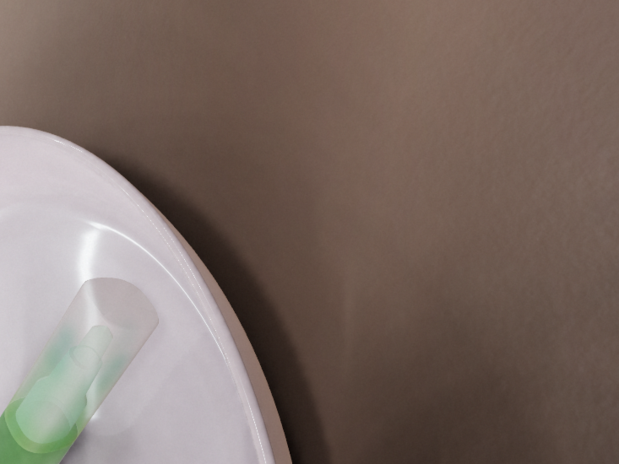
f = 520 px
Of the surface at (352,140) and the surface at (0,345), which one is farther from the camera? the surface at (0,345)
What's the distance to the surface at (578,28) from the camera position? 80mm
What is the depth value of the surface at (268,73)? 109mm
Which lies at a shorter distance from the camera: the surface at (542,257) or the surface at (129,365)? the surface at (542,257)
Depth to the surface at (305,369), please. 97mm
